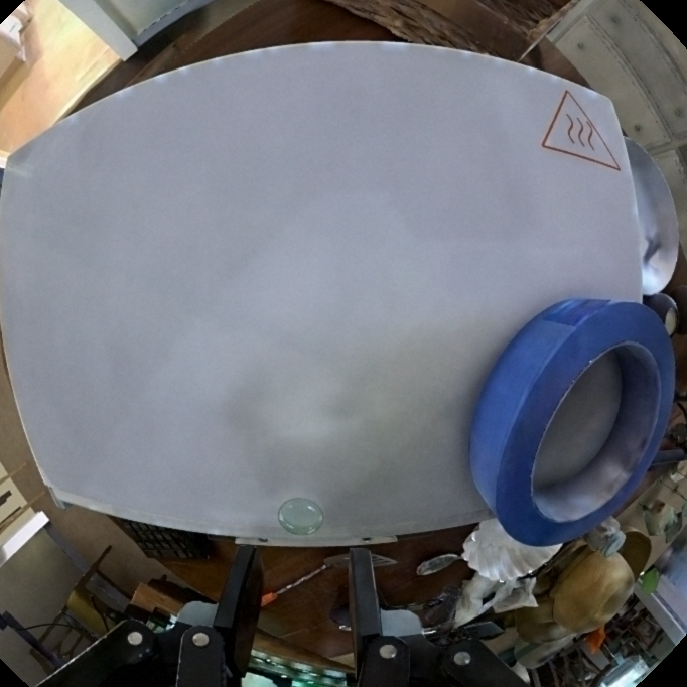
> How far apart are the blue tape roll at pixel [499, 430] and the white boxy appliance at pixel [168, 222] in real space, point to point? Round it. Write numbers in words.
fourteen centimetres
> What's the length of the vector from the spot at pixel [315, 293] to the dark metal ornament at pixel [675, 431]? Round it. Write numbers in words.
forty-four centimetres
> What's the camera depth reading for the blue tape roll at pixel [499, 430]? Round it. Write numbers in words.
nine centimetres
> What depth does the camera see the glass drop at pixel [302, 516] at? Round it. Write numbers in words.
eleven centimetres
